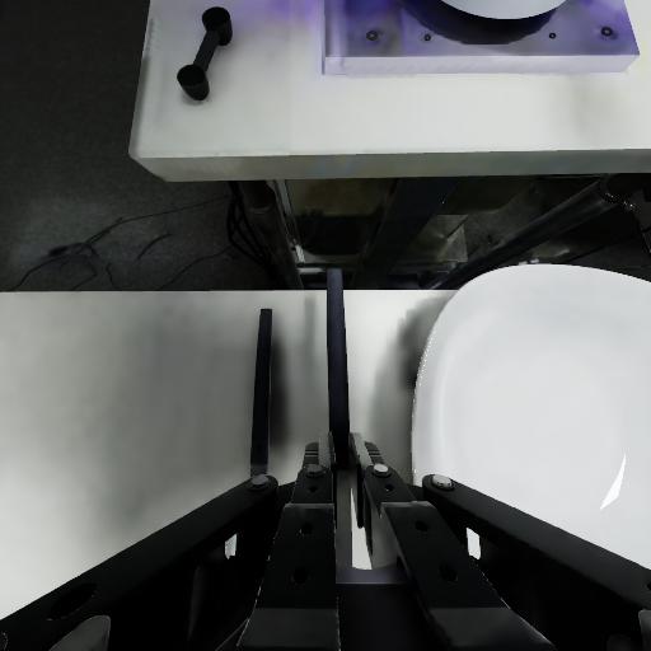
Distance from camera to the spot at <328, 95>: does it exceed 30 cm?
no
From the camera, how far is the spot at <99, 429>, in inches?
Maybe 6.2 in.
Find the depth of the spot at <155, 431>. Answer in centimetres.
It's roughly 15.7 cm from the lens.
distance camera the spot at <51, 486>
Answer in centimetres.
15.1 cm.
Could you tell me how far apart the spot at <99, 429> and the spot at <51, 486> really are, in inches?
approx 1.9 in
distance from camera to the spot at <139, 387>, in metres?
Approximately 0.162 m.
